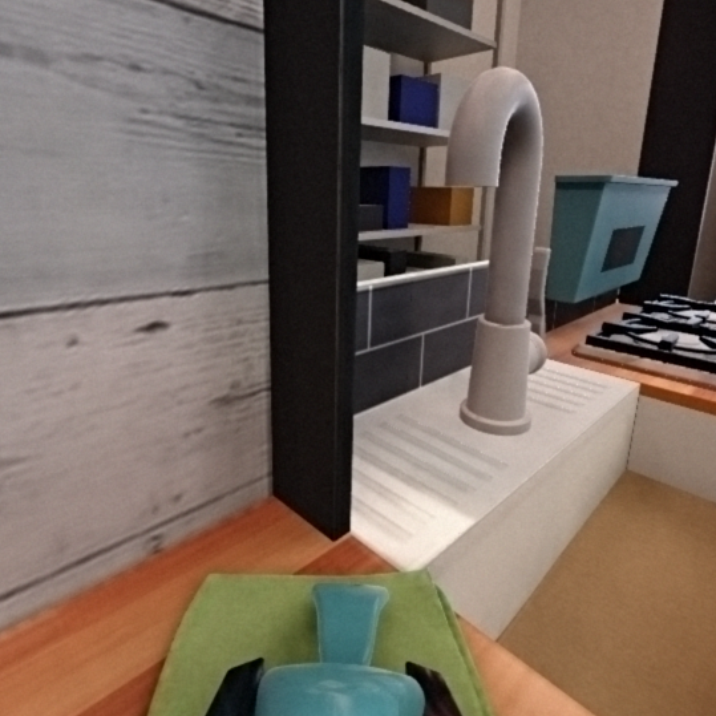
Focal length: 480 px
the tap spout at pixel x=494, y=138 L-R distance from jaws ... Right: 7.8 centimetres
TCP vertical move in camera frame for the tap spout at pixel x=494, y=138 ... Up
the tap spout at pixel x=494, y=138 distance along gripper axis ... 9.8 centimetres
